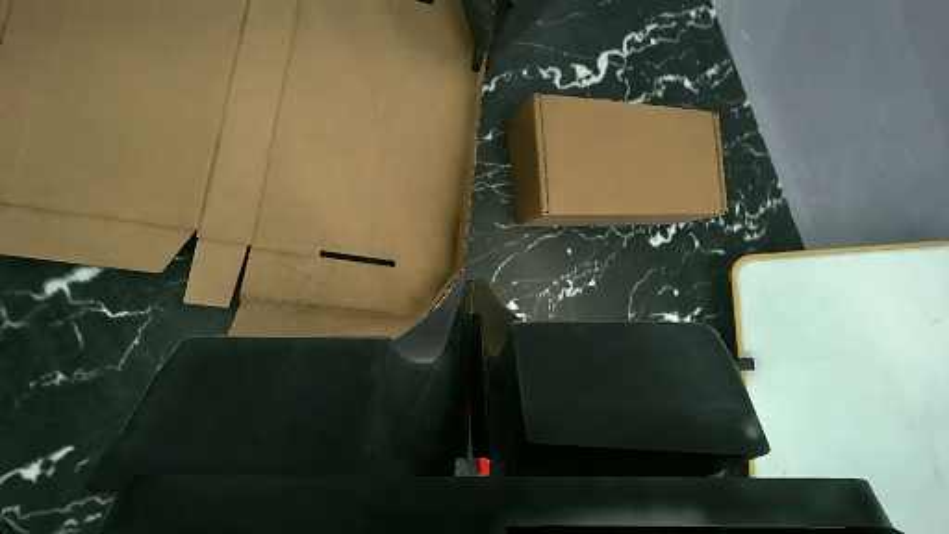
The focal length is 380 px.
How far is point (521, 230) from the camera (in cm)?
32.9
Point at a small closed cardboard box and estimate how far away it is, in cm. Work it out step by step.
Pixel: (664, 164)
Opposite edges: (510, 159), (722, 159)
Size in the image = 722 - 510 = 212 px
True size ≈ 19.1 cm
Depth = focal length * true size / size in the image = 380 * 19.1 / 212 = 34.2 cm
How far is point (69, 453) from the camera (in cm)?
22.8
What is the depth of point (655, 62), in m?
0.387
